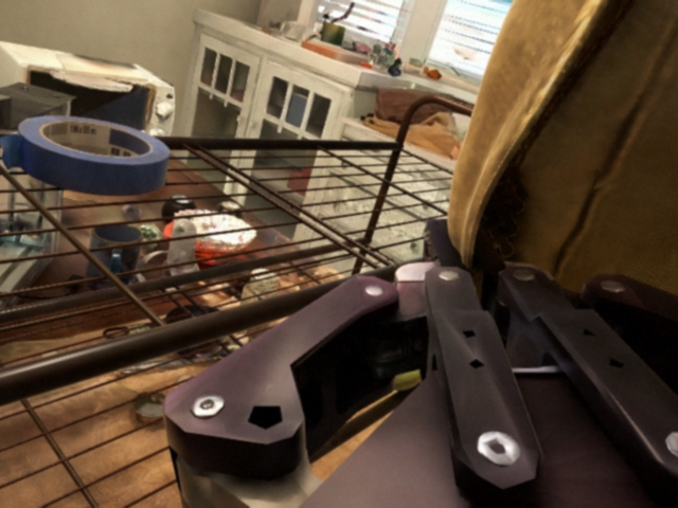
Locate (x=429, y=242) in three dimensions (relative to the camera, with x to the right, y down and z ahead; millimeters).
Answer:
(27, -3, 155)

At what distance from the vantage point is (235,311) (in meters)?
0.287

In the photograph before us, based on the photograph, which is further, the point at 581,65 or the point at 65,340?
the point at 65,340

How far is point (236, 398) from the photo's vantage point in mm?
87

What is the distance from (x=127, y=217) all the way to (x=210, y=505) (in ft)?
3.462

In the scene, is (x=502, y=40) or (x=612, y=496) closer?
(x=612, y=496)

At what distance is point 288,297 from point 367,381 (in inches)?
7.70

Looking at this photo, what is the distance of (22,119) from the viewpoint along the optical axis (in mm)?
623

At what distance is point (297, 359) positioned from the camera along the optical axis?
96 millimetres

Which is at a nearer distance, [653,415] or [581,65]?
[653,415]

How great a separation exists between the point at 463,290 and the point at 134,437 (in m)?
0.570

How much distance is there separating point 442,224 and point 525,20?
2.43 inches

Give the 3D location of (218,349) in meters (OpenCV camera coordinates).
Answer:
(-0.171, 0.136, 0.753)

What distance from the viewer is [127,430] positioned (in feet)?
1.950

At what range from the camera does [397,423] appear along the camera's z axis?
87 millimetres

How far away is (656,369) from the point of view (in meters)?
0.118

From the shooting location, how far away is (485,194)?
0.119 meters
